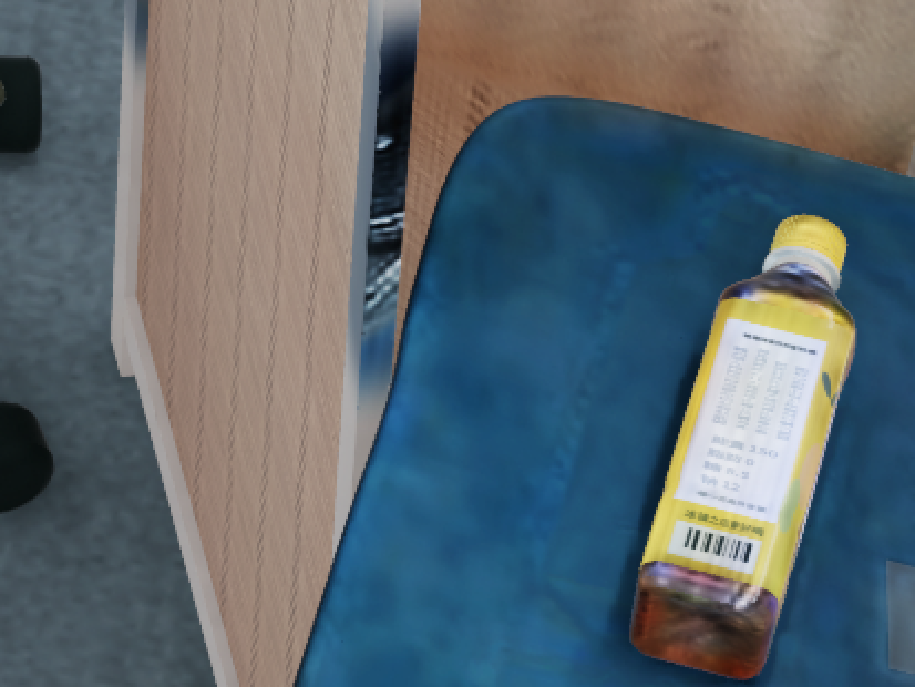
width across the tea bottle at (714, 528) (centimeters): 6
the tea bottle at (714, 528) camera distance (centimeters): 191
